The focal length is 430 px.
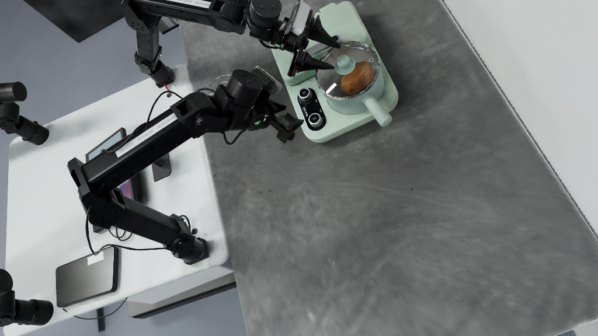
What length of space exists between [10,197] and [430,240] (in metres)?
1.330

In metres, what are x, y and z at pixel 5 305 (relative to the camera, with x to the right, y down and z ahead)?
(-0.728, 0.341, 1.079)

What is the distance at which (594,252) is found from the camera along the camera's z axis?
86.7 cm

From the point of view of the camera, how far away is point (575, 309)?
84.4 centimetres

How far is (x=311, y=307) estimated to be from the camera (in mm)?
1014

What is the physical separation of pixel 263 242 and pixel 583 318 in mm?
703

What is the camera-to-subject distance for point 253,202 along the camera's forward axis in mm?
1164

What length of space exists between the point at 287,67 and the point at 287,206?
14.70 inches

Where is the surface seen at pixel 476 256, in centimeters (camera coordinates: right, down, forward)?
(38.1, 19.2, 93.5)

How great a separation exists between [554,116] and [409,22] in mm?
513

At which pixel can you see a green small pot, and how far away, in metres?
[382, 115], 0.992 metres

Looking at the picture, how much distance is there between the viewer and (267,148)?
47.67 inches

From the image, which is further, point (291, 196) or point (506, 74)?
point (291, 196)

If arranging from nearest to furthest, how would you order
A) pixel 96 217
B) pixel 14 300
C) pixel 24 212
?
pixel 96 217 < pixel 14 300 < pixel 24 212

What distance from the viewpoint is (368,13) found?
1260mm

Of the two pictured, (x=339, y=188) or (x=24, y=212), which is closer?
(x=339, y=188)

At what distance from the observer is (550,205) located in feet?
3.029

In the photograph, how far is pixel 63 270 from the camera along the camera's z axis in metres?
1.240
